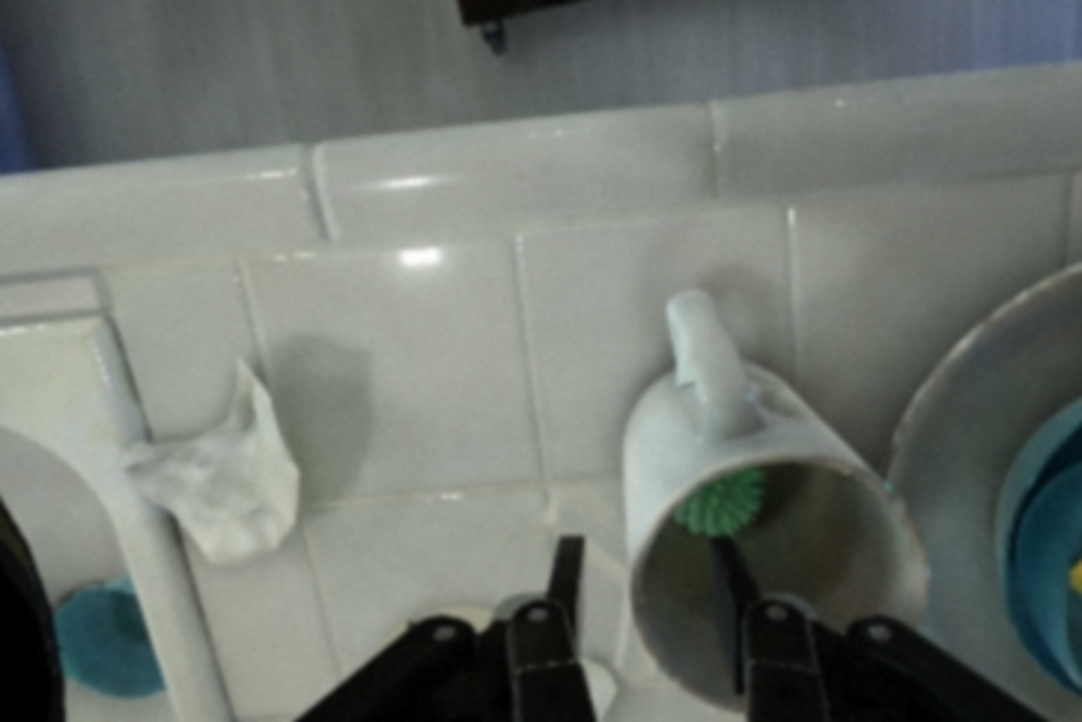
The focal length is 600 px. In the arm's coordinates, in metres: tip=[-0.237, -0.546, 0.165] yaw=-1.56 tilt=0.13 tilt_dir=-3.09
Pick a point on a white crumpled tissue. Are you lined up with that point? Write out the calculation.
White crumpled tissue: at (225, 475)
Spot straight below the gripper: (635, 451)
Gap right in the image ~ -0.168 m
Gap up in the image ~ -0.008 m
Image right, in the arm's axes = (cos(yaw), sin(yaw)) = (cos(-1.56), sin(-1.56)) = (0.011, -1.000)
Image up, in the arm's axes = (-sin(yaw), cos(yaw)) = (1.000, 0.011)
Move = gap right * image right + gap up * image up = -0.168 * (0.011, -1.000) + (-0.008) * (1.000, 0.011) = (-0.010, 0.168) m
New position = tip + move = (-0.237, -0.546) + (-0.010, 0.168) = (-0.247, -0.378) m
Distance to move = sqrt((-0.010)**2 + 0.168**2) = 0.168 m
Lined up (within 0.02 m)? 0.168 >= 0.02, so no
